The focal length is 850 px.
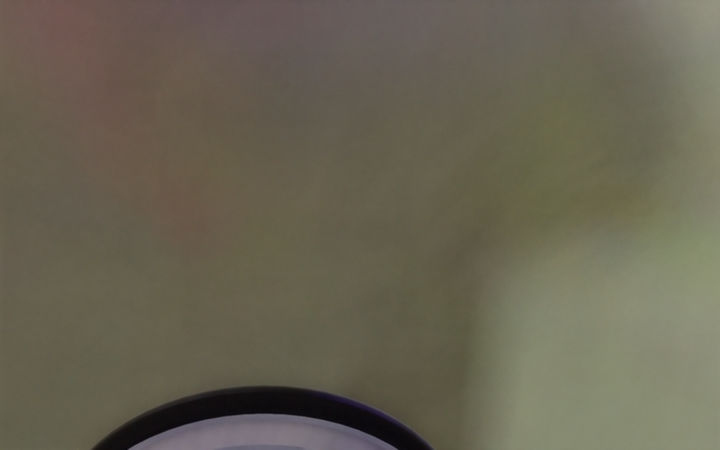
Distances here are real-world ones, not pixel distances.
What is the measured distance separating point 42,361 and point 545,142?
0.08 meters

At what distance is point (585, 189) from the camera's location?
12.2cm

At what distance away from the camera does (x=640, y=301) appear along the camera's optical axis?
0.13 meters

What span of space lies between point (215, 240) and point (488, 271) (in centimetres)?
4.1

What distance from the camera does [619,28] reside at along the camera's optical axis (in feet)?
0.37

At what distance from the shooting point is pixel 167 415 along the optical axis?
7.8cm

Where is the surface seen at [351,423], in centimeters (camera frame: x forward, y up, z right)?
(7.9, -1.8, -0.1)

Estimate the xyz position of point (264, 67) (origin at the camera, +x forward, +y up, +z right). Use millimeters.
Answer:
(114, 21, -13)

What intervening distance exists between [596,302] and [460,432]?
1.19 inches

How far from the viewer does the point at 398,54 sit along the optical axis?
0.373ft

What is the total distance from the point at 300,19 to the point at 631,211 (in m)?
0.06

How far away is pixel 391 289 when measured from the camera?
0.13 meters

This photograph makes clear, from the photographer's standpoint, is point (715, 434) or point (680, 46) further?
point (715, 434)

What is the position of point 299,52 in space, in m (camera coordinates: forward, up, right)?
(0.113, 0.023, -0.008)

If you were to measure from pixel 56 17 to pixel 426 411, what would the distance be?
7.9cm

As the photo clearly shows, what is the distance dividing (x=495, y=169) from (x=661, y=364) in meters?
0.04

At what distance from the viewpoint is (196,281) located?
0.12m

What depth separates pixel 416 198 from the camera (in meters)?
0.12

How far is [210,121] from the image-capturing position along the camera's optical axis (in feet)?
0.38
